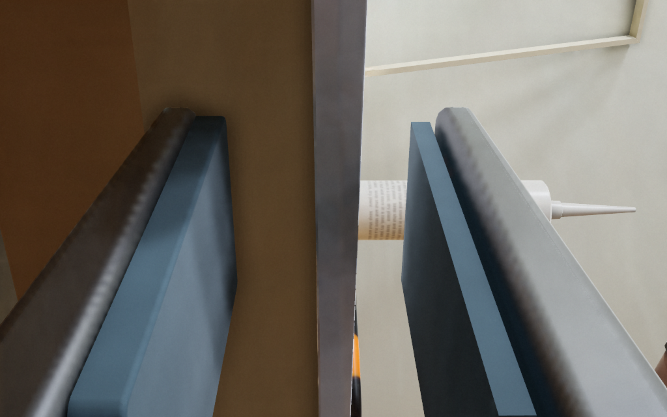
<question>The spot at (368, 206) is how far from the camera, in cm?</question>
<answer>Approximately 64.1 centimetres.</answer>
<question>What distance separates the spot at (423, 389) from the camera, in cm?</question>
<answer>Depth: 6.5 centimetres.</answer>
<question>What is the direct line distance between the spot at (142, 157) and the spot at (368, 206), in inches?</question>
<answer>It comes to 22.9 inches.</answer>
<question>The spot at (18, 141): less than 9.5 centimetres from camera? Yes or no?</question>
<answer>No.</answer>
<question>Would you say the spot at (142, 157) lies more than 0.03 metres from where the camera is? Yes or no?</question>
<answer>Yes.</answer>
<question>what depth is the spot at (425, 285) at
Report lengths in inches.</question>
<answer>Roughly 2.5 inches.</answer>
